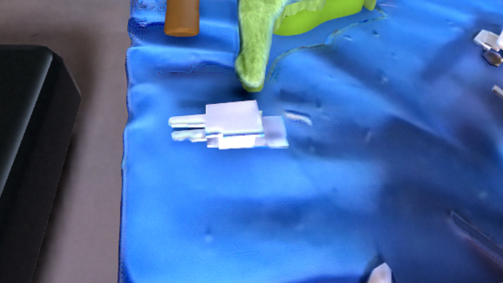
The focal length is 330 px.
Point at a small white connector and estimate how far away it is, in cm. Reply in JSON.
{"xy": [247, 122], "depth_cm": 13.7}
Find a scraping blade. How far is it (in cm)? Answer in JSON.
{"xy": [181, 7], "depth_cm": 18.8}
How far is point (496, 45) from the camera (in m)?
0.22
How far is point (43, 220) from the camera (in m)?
0.57
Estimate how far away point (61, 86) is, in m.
0.65
